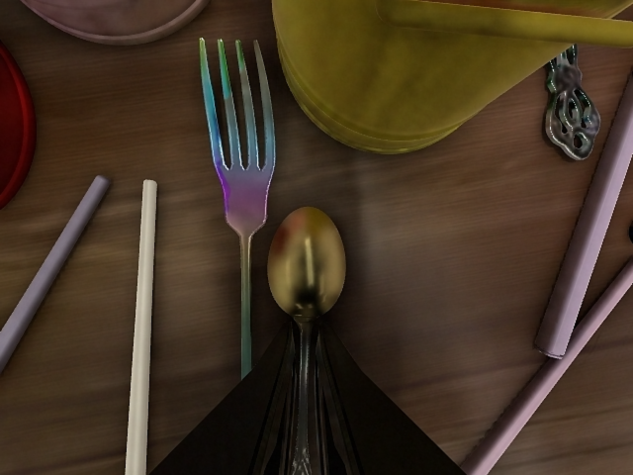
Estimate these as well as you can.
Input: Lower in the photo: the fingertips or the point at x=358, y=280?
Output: the fingertips
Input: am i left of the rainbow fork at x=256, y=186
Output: nope
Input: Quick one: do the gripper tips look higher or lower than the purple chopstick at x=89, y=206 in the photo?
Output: lower
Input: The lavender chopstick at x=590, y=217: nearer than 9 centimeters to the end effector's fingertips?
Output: nope
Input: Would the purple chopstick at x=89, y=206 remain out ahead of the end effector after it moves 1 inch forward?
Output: nope
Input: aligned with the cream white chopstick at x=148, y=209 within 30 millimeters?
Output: nope
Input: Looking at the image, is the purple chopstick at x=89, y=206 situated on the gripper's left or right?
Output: left
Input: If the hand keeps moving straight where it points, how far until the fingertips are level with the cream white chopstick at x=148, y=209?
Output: 0.6 inches
